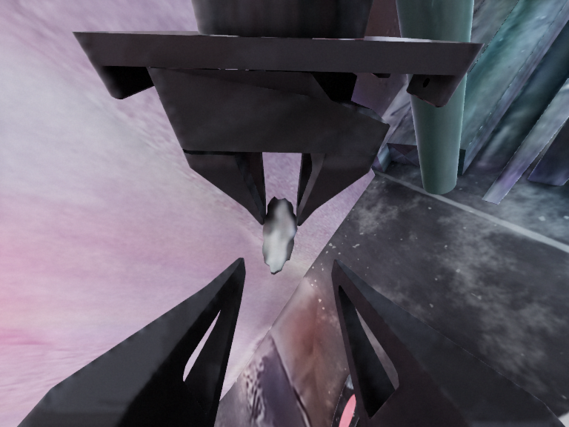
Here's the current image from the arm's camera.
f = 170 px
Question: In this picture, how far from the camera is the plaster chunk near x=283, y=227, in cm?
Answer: 12.6 centimeters

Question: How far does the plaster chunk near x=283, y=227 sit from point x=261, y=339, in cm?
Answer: 35.8 centimeters

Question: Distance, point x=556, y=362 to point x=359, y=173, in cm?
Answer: 29.8 centimeters

